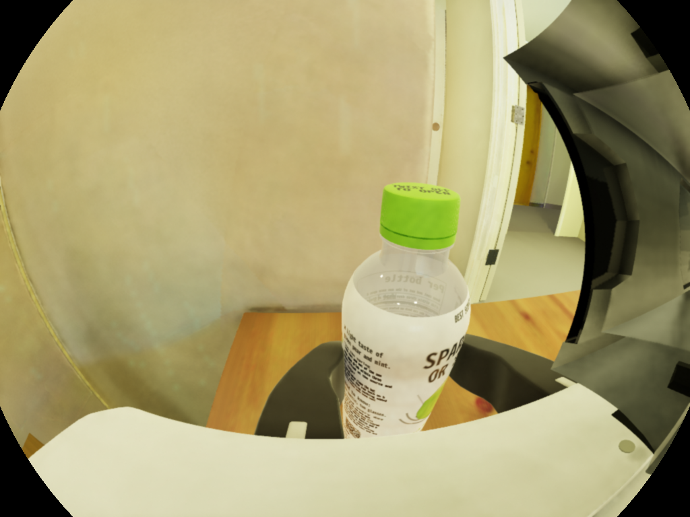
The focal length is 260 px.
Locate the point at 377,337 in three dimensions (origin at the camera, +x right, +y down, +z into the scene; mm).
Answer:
(12, 30, 94)

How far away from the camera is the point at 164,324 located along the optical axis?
1.339 ft

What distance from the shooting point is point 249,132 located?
0.286 m

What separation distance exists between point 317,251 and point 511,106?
1363mm

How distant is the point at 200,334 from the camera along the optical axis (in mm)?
428

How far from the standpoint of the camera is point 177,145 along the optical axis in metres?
0.276

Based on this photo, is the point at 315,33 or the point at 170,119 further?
the point at 170,119

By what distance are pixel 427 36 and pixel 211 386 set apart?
78.2 centimetres

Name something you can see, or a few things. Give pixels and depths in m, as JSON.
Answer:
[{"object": "white water bottle", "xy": [409, 345], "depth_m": 0.089}]

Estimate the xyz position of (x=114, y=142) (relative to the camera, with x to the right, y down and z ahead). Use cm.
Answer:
(-34.4, -17.4, 24.9)

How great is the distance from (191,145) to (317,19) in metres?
0.231

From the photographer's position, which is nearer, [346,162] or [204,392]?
[346,162]

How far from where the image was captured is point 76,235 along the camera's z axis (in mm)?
297

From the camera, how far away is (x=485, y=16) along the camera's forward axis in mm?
865

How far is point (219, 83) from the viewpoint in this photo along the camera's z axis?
0.248m

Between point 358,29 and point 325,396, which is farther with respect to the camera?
point 358,29

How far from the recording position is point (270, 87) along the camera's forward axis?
263mm

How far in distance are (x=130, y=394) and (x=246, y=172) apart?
781 millimetres
